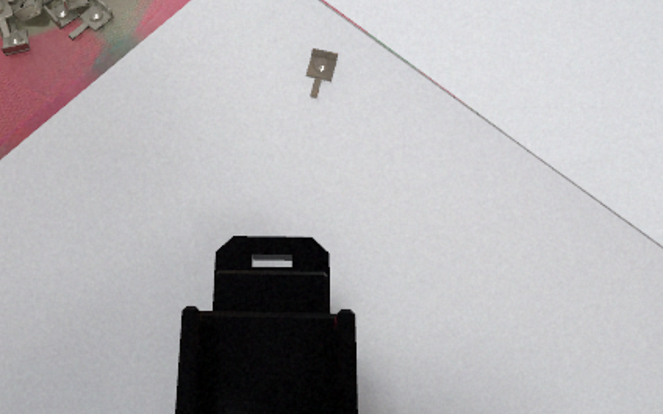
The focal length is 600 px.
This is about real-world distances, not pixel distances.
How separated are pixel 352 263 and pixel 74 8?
0.390 ft

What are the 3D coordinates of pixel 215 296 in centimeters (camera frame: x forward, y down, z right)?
(11.2, 1.7, -2.2)

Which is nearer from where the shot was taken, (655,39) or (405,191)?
(405,191)

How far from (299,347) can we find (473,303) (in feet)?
0.24

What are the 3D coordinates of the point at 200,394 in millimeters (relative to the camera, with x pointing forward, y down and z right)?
(96, 31, -22)

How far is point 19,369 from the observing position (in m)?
0.14

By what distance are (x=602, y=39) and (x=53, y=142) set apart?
0.553 feet

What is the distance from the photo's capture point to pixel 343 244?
0.17 metres

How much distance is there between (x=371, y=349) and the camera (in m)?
0.16

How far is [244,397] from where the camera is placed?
0.10 m

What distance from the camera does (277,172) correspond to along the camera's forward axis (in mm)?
174

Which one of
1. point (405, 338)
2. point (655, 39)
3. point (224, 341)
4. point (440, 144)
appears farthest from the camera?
point (655, 39)

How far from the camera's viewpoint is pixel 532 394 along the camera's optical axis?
0.519 ft

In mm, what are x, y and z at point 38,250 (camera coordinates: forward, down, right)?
(157, 12, -81)

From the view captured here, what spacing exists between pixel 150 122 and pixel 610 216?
13.2 cm

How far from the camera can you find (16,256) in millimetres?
155

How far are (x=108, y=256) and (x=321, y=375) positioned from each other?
0.08 m

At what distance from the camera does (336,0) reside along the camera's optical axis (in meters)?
0.20

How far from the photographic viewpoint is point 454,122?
0.611 ft

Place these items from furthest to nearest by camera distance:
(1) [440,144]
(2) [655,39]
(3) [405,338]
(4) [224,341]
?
1. (2) [655,39]
2. (1) [440,144]
3. (3) [405,338]
4. (4) [224,341]

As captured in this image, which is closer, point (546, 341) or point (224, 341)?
point (224, 341)

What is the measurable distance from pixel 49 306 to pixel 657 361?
0.521ft
